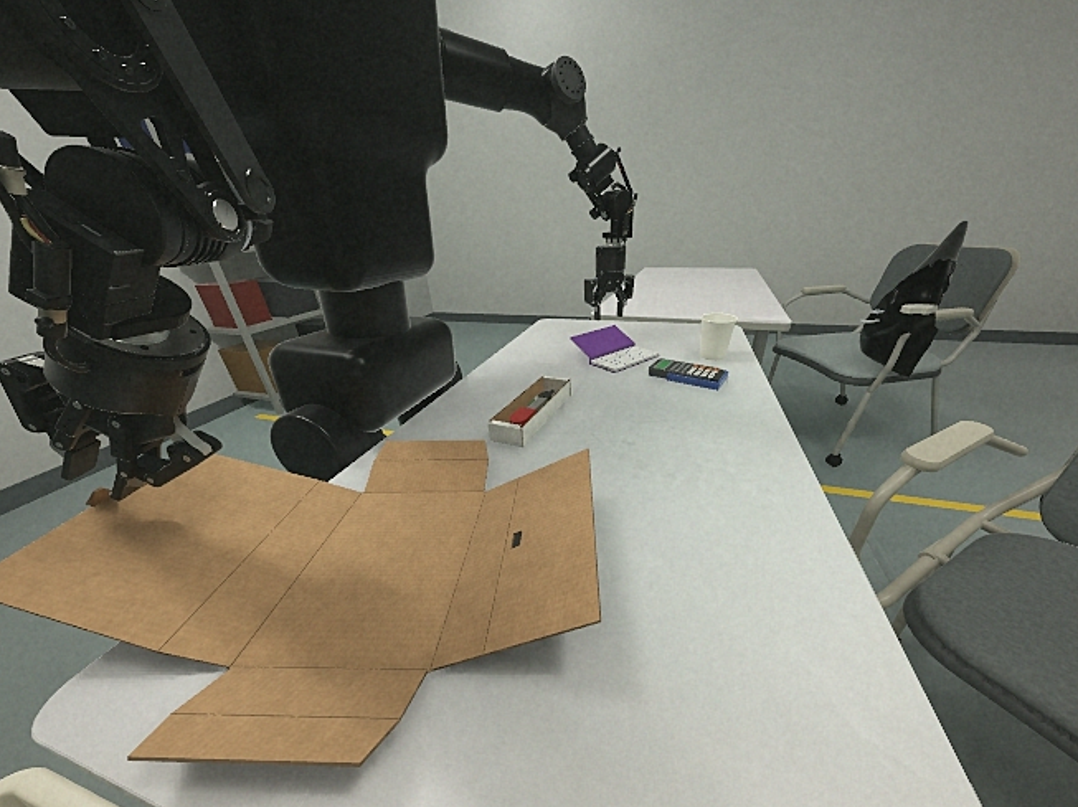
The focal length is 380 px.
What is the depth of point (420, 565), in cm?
36.3
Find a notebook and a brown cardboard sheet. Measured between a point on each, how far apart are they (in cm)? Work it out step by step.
Notebook: at (605, 350), depth ≈ 85.6 cm
Brown cardboard sheet: at (299, 689), depth ≈ 26.1 cm
Difference in the image plane ≈ 45.1 cm
Depth difference = 85.6 - 26.1 = 59.5 cm
Distance = sqrt(difference in the image plane^2 + depth difference^2) = sqrt(45.1^2 + 59.5^2) = 74.7 cm
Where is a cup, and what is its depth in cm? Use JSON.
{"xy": [717, 330], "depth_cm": 78.7}
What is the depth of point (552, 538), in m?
0.328
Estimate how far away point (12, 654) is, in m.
1.076
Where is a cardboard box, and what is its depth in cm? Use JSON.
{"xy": [501, 424], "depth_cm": 54.0}
